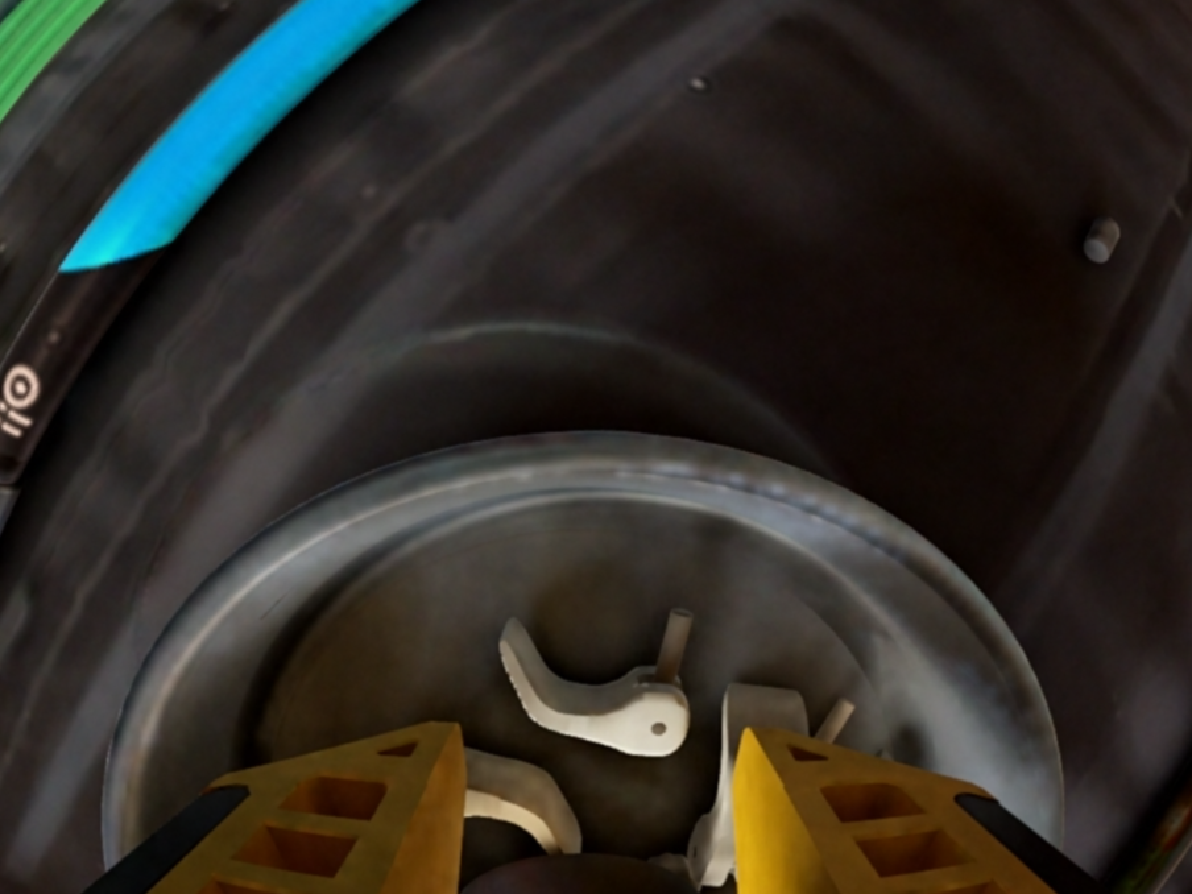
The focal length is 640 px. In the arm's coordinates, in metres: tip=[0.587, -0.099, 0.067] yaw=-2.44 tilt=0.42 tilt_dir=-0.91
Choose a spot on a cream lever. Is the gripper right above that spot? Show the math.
Cream lever: pixel (653, 696)
Where the gripper would land: (600, 731)
Offset right in the image: about 0.008 m
Offset up in the image: about 0.006 m
Image right, in the arm's axes = (cos(yaw), sin(yaw)) = (cos(-2.44), sin(-2.44)) = (-0.764, -0.645)
Image up, in the arm's axes = (-sin(yaw), cos(yaw)) = (0.645, -0.764)
Move = offset right * image right + offset up * image up = 0.008 * (-0.764, -0.645) + 0.006 * (0.645, -0.764) = (-0.002, -0.010) m
Goal = tip + move = (0.587, -0.099) + (-0.002, -0.010) = (0.585, -0.109) m
Distance to move = sqrt((-0.002)^2 + (-0.010)^2) = 0.010 m
Lined up (within 0.02 m)? 0.010 < 0.02, so yes
